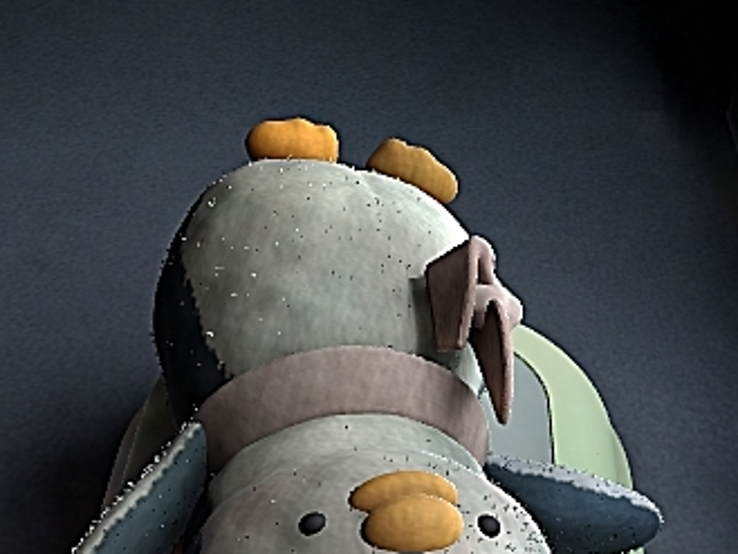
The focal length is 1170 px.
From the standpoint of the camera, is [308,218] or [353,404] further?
[308,218]

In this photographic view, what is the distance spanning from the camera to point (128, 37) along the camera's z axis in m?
0.78

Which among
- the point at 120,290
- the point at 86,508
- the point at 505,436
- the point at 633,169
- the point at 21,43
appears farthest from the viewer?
the point at 21,43

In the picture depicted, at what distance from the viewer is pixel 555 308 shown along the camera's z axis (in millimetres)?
588

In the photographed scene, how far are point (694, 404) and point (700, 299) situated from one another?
0.07 metres

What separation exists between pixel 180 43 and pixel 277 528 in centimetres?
52.7

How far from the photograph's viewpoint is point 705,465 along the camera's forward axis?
1.685 ft

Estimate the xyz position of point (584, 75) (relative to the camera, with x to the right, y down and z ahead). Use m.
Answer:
(0.143, -0.134, 0.758)

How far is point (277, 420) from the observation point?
1.123ft

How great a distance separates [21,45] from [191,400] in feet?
1.56

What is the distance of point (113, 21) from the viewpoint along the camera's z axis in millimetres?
794

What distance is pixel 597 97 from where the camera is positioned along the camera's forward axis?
0.74m

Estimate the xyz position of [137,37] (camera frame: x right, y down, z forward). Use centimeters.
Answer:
(-15.4, -16.1, 77.9)

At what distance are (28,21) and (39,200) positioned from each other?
0.20 meters

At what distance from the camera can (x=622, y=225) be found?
2.098 ft

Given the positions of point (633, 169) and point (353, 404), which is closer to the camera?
point (353, 404)

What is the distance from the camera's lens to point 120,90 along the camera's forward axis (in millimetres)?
729
